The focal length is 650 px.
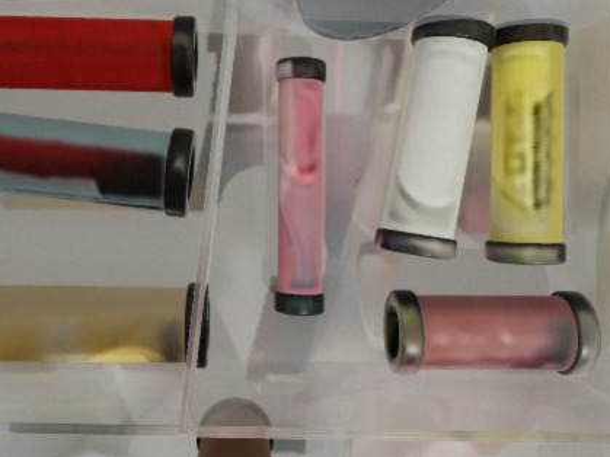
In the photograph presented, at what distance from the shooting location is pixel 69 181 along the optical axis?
138mm

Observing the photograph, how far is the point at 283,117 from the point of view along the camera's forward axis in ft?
0.496

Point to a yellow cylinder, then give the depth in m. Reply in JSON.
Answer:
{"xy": [535, 147], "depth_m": 0.150}

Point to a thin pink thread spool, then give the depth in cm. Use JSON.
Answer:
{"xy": [306, 156], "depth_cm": 15.0}

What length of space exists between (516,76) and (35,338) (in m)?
0.121

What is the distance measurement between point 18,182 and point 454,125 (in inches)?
3.81

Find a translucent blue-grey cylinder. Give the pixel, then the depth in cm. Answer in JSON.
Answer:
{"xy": [147, 157], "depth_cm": 13.8}

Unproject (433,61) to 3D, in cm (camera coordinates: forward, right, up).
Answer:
(14.8, 2.8, 3.7)

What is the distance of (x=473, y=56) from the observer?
5.81 inches

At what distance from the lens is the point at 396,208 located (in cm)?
15.0

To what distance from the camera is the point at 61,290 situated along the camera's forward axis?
0.471 ft

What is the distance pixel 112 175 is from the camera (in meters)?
0.138

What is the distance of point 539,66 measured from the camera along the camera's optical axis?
0.149 metres

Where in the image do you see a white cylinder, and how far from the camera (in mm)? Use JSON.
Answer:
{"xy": [433, 189], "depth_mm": 147}

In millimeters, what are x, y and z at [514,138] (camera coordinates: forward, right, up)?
(152, 47, 20)

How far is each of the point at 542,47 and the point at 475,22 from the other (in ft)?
0.054

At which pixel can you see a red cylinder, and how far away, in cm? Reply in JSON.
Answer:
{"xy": [51, 66], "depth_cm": 13.8}

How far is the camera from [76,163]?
13.7 centimetres
